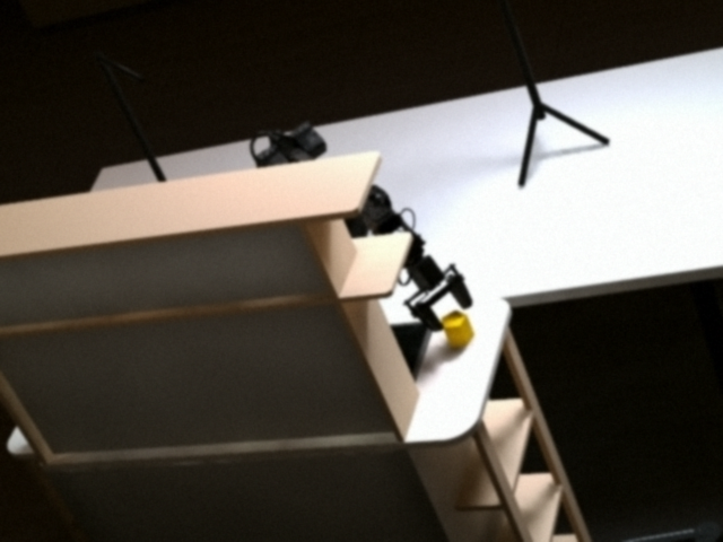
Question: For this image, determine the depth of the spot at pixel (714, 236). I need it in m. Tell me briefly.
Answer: It's roughly 2.54 m from the lens.

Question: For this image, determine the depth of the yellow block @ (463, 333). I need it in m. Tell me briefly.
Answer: It's roughly 2.35 m from the lens.

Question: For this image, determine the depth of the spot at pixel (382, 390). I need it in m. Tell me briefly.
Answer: It's roughly 2.19 m from the lens.

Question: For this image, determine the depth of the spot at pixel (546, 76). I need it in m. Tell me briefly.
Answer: It's roughly 3.98 m from the lens.

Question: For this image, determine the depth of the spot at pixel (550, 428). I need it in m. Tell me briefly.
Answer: It's roughly 2.99 m from the lens.

